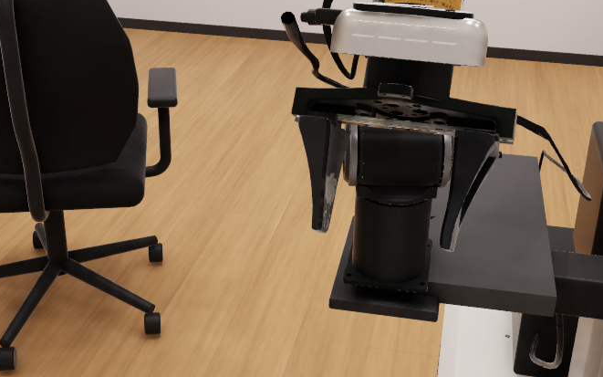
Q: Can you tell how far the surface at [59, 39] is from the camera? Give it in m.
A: 1.75 m.
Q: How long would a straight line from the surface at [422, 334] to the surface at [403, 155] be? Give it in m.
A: 1.52 m.
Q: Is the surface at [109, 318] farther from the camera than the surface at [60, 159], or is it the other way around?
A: The surface at [109, 318].
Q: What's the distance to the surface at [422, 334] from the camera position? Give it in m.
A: 2.21 m.
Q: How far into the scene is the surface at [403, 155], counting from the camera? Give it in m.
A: 0.76 m.
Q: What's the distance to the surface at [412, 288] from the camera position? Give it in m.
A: 0.81 m.
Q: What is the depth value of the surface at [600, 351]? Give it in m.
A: 1.13 m.
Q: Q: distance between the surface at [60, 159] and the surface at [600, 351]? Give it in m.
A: 1.26 m.
